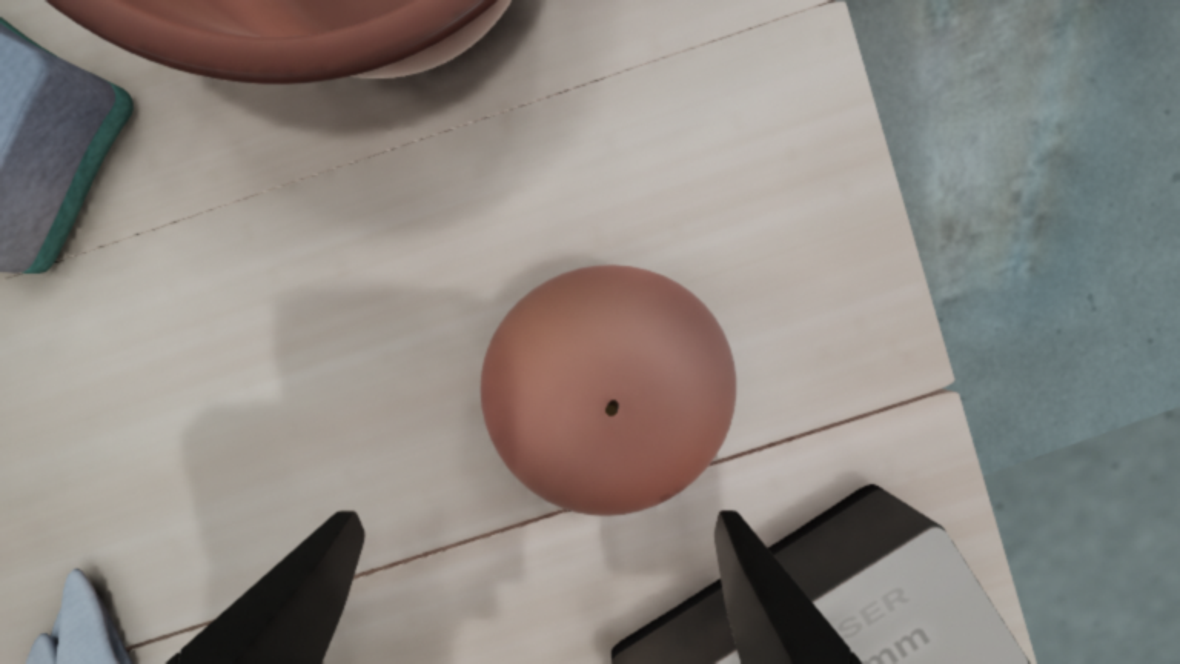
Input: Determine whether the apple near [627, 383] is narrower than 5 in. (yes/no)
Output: yes
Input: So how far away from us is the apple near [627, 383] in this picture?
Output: roughly 10.3 cm
